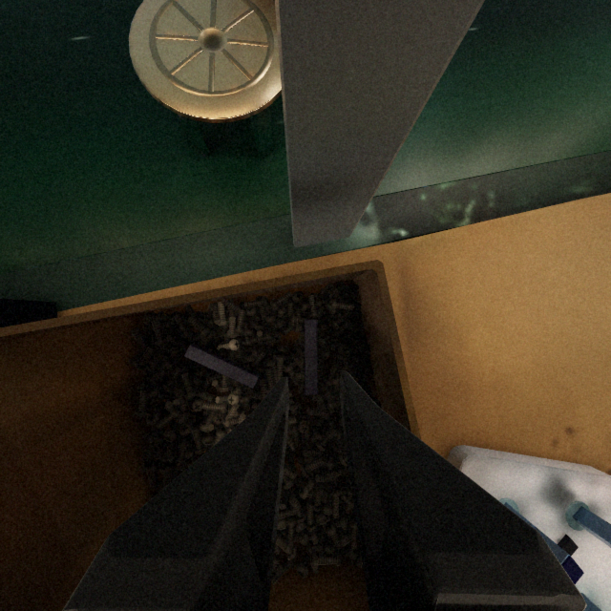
**Estimate the distance between the camera and the spot at (592, 546). (in metres)**
~0.181 m.

**Along the optical axis, what's the offset from the spot at (47, 159) to the spot at (548, 59)? (in metres)**
~0.042 m.

**How far does the rectangular bar near (308, 372) lie from the point of view of this shot? (in metres)**
~0.155 m.

